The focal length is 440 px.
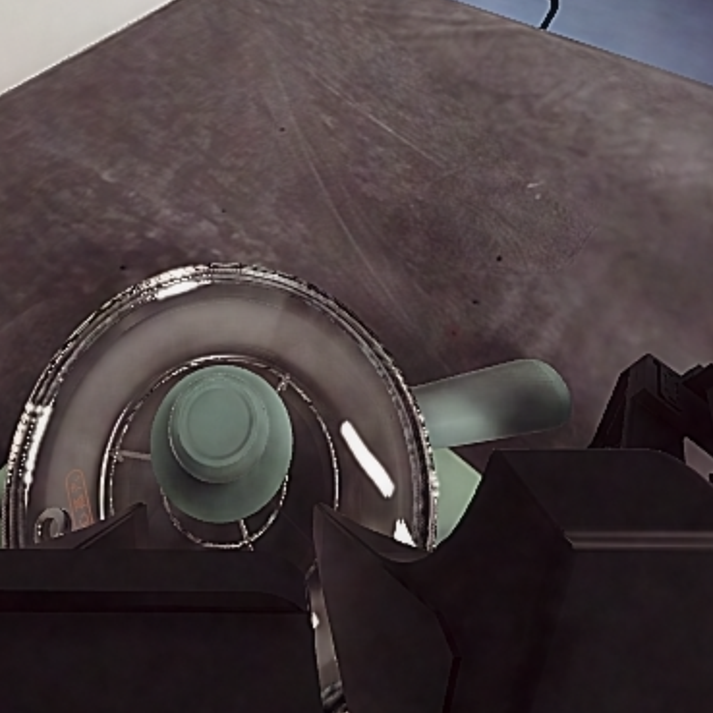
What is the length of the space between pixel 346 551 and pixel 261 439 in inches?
1.50

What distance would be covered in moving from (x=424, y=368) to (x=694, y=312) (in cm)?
23.3

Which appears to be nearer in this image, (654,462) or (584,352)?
(654,462)

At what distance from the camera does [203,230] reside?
359 millimetres

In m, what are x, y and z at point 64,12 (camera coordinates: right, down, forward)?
(-0.336, -0.394, 0.347)

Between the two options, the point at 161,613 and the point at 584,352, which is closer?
the point at 161,613

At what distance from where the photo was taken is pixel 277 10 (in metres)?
0.49

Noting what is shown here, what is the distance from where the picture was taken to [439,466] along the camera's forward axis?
0.954 feet

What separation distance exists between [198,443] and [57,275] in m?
0.28

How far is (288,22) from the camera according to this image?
1.588 ft

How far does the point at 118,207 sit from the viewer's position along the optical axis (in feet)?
1.13

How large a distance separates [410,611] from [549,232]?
1.388 ft

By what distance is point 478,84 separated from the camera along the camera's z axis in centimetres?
50.5

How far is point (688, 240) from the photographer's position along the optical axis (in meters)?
0.47

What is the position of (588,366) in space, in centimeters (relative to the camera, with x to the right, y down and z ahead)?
(15.7, -1.2, 40.4)

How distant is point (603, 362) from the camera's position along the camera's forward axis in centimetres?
40.8
